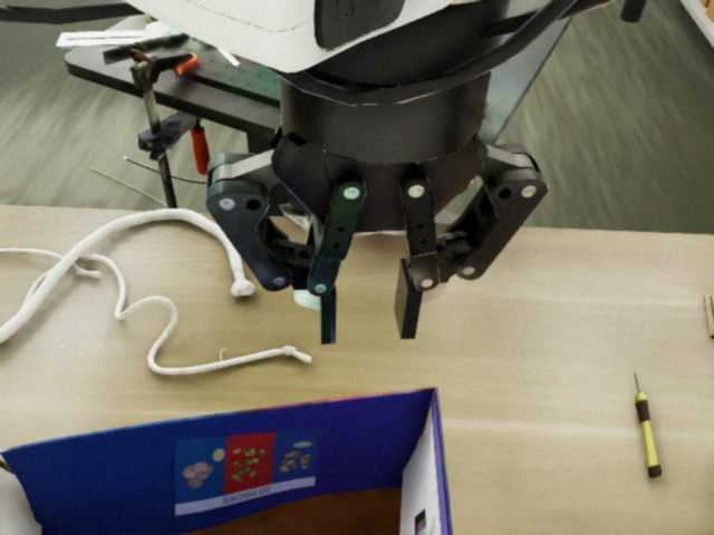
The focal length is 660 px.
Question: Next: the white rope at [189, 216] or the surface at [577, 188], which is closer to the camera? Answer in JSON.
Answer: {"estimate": "white rope at [189, 216]"}

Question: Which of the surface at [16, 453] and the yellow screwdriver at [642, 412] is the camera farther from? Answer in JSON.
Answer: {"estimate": "yellow screwdriver at [642, 412]"}

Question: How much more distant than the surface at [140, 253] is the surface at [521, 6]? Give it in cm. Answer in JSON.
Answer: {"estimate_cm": 29}

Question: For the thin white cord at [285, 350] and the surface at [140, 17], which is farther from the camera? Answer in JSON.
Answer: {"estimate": "surface at [140, 17]"}

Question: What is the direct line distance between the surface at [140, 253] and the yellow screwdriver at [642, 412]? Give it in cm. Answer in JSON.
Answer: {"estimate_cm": 58}

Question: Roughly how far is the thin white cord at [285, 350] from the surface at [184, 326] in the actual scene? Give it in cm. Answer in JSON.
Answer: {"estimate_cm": 12}

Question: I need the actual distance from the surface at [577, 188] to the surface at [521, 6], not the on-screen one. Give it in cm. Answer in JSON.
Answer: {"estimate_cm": 105}

